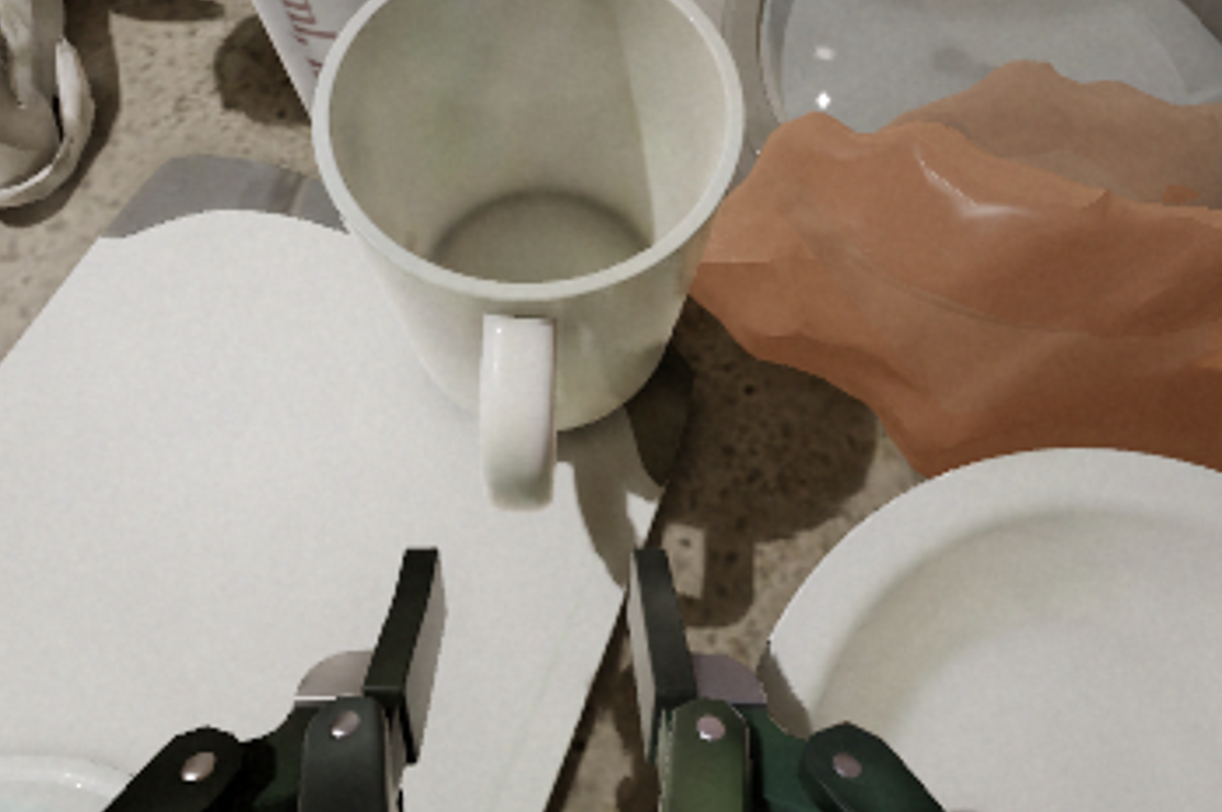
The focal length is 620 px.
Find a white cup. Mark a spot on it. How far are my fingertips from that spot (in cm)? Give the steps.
Where the fingertips would meet: pixel (536, 581), depth ≈ 14.1 cm
White cup: pixel (568, 222), depth ≈ 22.8 cm
Forward = object depth − fingertip depth = 22.8 − 14.1 = 8.7 cm
Right of the fingertips ≈ 0.9 cm
Down from the fingertips ≈ -11.0 cm
Straight-line distance = √(forward² + right² + down²) = √(8.7² + 0.9² + (-11.0)²) = 14.1 cm
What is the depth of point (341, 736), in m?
0.09
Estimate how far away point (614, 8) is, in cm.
15.4
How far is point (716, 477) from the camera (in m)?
0.22
